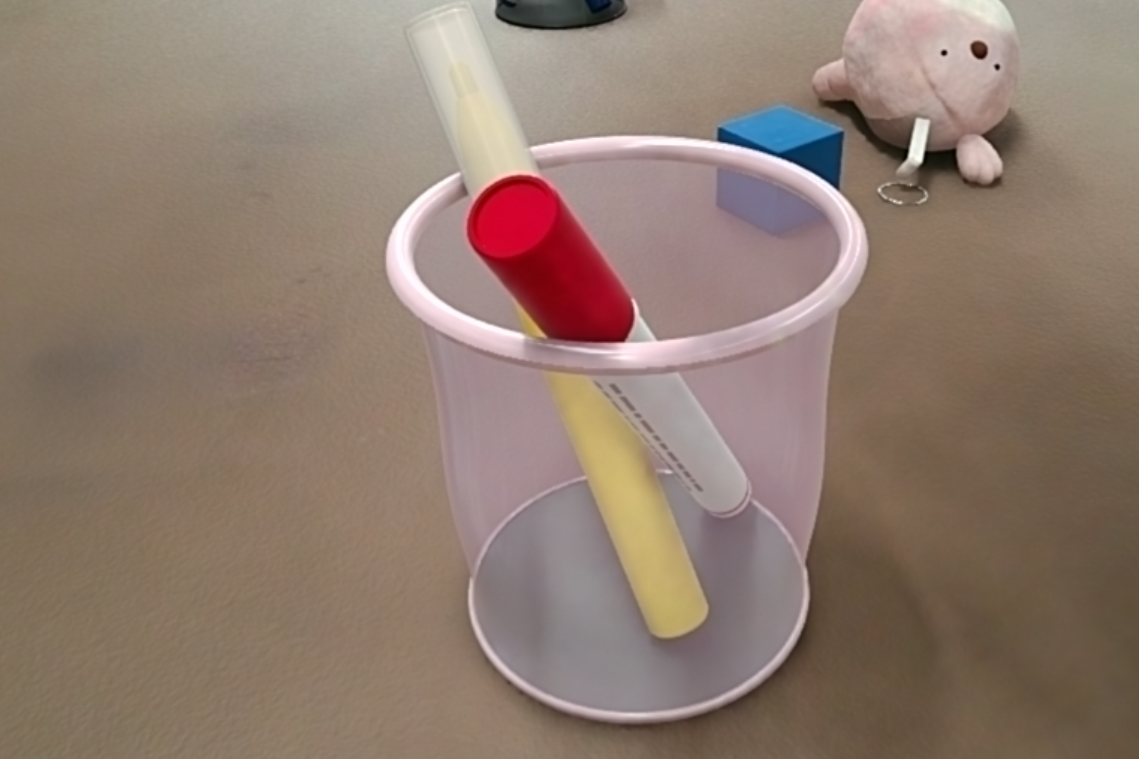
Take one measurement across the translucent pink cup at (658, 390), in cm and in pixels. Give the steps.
Actual span ≈ 12.4 cm
Edge pixels: (598, 137), (733, 700)
Span in the image = √((733 − 598)² + (700 − 137)²) = 579 px
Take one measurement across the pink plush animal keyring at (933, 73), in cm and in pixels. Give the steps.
Actual span ≈ 8.0 cm
Edge pixels: (863, 1), (989, 130)
Span in the image = √((989 − 863)² + (130 − 1)²) = 180 px
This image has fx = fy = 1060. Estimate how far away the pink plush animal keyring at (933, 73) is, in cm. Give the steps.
Depth = focal length × actual span / span in the image = 1060 × 8.0 / 180 = 47.1 cm
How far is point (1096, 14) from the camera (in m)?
0.64
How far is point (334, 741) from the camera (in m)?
0.22
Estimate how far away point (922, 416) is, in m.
0.31
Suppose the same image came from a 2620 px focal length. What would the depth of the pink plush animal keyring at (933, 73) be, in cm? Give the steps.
Depth = focal length × actual span / span in the image = 2620 × 8.0 / 180 = 116.4 cm
